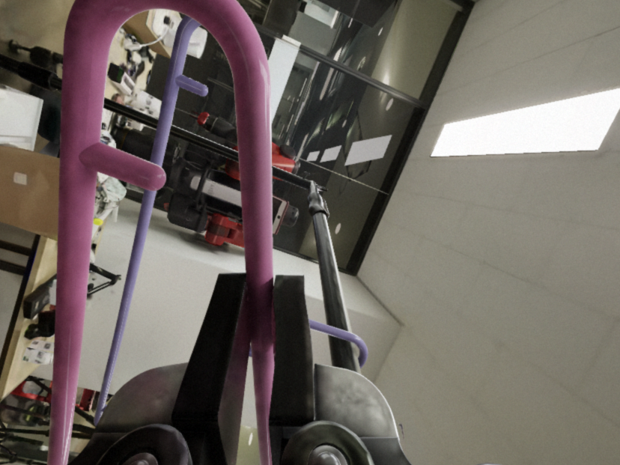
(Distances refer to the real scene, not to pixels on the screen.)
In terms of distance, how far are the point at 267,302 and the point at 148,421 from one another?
0.118ft

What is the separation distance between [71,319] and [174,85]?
12.4 centimetres

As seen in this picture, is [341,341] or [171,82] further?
[341,341]

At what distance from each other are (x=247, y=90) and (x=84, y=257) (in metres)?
0.057

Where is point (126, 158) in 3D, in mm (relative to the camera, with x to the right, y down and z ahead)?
(-38, -15, 59)

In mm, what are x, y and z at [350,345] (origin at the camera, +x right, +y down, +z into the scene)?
(31, 94, 258)

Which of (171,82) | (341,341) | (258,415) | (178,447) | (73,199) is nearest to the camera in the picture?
(178,447)

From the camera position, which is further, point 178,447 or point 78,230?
point 78,230

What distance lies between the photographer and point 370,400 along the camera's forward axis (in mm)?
52

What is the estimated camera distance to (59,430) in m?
0.100

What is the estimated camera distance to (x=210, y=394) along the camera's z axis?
0.047 metres

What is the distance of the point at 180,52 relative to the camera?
143 millimetres

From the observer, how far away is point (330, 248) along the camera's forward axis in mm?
392

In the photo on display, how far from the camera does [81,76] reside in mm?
50

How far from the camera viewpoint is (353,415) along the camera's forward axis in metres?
0.050

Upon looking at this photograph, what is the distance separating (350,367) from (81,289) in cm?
20.6

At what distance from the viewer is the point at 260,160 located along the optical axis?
0.059 metres
